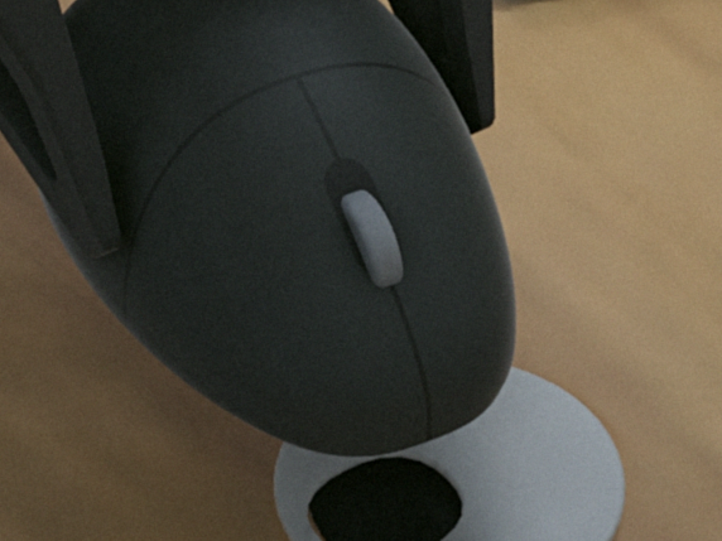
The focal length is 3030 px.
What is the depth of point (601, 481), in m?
0.59
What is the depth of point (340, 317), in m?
0.52
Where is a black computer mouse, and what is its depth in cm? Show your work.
Pixel: (347, 303)
Edges: (98, 295), (460, 114)
Span in pixels = sqrt((460 - 98)^2 + (295 - 114)^2) = 405 px
True span: about 7.3 cm
Distance from the camera = focal length * true span / span in pixels = 3030 * 7.3 / 405 = 54.6 cm
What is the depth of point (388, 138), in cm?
53.4
